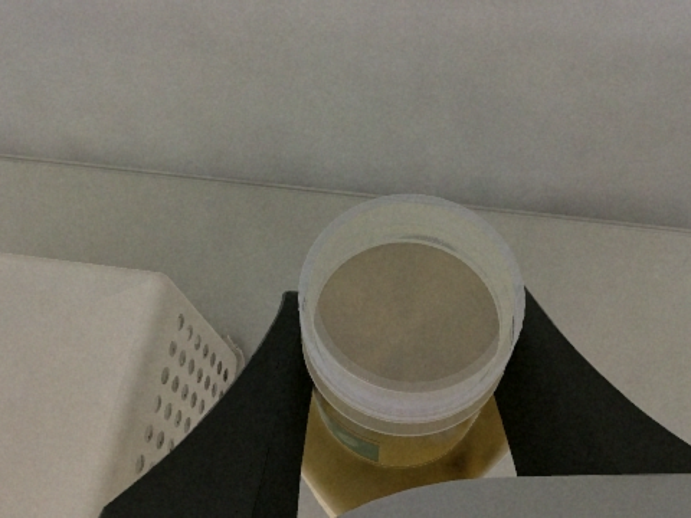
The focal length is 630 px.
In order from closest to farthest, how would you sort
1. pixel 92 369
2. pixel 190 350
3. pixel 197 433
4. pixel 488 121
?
pixel 197 433, pixel 92 369, pixel 190 350, pixel 488 121

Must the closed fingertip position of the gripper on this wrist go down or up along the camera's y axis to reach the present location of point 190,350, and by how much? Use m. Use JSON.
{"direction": "down", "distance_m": 0.035}

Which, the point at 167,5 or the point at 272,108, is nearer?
the point at 167,5

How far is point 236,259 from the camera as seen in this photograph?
491mm

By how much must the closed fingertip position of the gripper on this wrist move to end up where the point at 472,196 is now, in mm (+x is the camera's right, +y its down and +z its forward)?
(88, -66, 351)

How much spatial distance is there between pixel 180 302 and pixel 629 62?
285mm

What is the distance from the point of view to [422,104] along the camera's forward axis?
40.9 centimetres

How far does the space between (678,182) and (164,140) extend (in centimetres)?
38.1

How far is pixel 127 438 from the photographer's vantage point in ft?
0.962

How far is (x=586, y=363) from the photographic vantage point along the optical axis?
0.109 m

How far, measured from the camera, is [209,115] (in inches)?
17.77

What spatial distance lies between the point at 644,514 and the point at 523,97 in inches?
15.76

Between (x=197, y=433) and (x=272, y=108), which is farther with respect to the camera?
(x=272, y=108)

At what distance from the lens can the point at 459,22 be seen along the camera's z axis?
346 mm

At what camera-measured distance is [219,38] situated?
1.257ft

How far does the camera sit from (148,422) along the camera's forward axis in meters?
0.314

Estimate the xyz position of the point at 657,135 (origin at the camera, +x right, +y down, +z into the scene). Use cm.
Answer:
(20.4, -8.0, 40.3)

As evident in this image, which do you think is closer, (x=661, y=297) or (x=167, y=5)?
(x=167, y=5)

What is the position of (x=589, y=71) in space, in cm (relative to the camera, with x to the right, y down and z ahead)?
(14.3, -11.0, 36.3)

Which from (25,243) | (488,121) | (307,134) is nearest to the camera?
(488,121)

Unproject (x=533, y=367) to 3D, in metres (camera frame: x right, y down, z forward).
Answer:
(0.035, 0.020, 0.116)

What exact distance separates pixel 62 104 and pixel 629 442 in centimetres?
46.8

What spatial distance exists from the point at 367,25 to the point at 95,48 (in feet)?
0.585

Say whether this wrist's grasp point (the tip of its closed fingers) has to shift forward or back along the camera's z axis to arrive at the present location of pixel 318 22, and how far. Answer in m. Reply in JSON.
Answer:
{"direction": "forward", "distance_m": 0.217}

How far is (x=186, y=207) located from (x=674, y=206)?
38.0 cm

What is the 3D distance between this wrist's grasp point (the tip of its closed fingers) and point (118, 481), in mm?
203

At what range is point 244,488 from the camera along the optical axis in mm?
86
